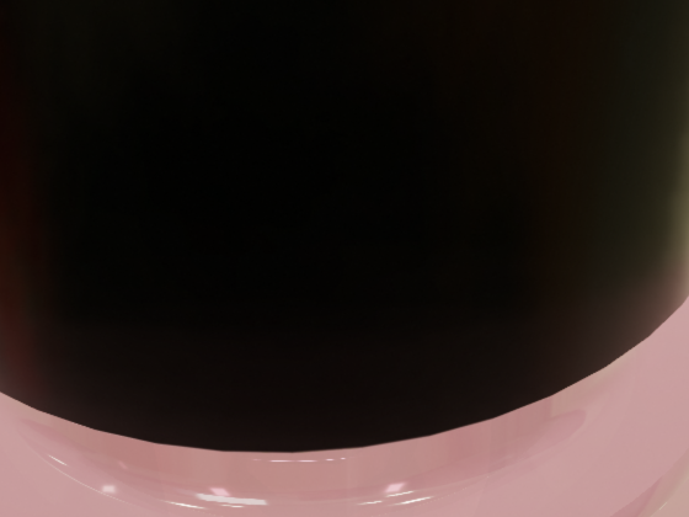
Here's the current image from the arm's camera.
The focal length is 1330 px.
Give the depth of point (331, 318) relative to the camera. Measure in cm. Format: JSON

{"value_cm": 3.0}

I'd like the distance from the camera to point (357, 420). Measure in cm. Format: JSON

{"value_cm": 3.2}

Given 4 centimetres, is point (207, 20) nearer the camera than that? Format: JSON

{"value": true}

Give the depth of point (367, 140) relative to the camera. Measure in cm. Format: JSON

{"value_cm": 2.7}

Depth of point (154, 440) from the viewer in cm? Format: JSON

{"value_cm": 3.2}

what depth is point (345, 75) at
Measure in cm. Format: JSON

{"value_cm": 2.6}

